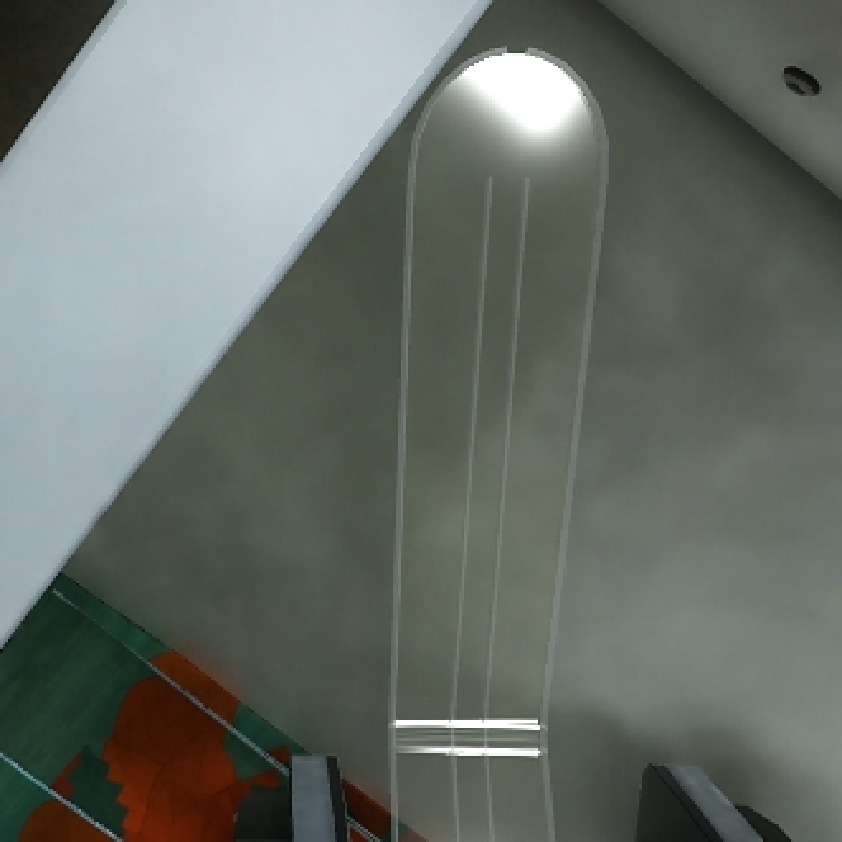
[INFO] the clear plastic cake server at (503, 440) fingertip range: 54 millimeters.
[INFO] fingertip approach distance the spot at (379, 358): 20 millimeters.
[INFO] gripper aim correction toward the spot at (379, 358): 13 millimeters left, then 63 millimeters up.
